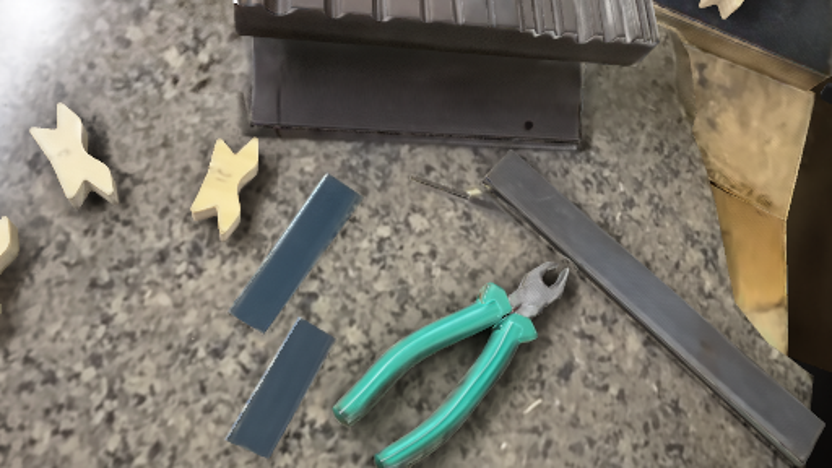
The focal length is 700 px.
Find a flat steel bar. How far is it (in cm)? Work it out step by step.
Location: (567, 225)
Edge pixels: (497, 162), (813, 448)
Span in pixels = √((813 - 497)² + (448 - 162)²) = 426 px
Physical span ≈ 26.1 cm
Distance from the camera = focal length × physical span / span in pixels = 700 × 26.1 / 426 = 42.9 cm
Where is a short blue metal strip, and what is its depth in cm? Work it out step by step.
Location: (265, 408)
Edge pixels: (246, 449), (316, 326)
Span in pixels = √((316 - 246)² + (449 - 326)²) = 142 px
Physical span ≈ 7.4 cm
Distance from the camera = focal length × physical span / span in pixels = 700 × 7.4 / 142 = 36.5 cm
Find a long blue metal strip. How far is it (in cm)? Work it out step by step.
Location: (317, 216)
Edge pixels: (244, 323), (345, 185)
Span in pixels = √((345 - 244)² + (323 - 185)²) = 171 px
Physical span ≈ 10.0 cm
Distance from the camera = focal length × physical span / span in pixels = 700 × 10.0 / 171 = 40.9 cm
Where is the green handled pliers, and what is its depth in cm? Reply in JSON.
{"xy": [403, 452], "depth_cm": 36.7}
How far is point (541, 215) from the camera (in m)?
0.437
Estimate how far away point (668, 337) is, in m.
0.431
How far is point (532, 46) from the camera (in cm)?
41.2
